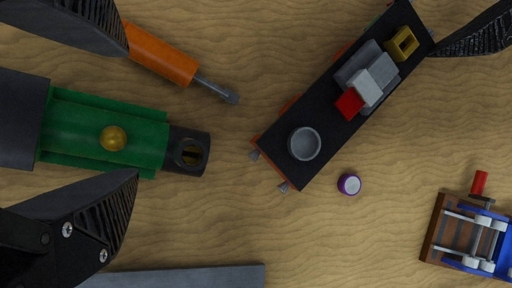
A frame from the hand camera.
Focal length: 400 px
Input: sideways move needed to align with the red plug at (346,108) (m)? Use signs: + is right.
Output: +0.113
Input: What is the depth gap between the gripper fingertips and the red plug at (346,108), along the approach direction only (m)?
Output: 0.081
Input: Give the lateral move that would center the gripper on the toy train at (313,143). In m, please. Positive means right.
Output: +0.091
Input: From the wrist cam's point of view, where is the track at (459,244) relative to the gripper's aim, horizontally and vertically (m)? Count right and up as positive.
Output: (+0.230, -0.122)
Input: Along the gripper frame's vertical axis, how far is the red plug at (346,108) from where the gripper points (m)? Count up as positive.
Output: +0.004
Input: The screwdriver at (154,58): does the gripper go up or down in its camera picture to point straight at it?
Output: up
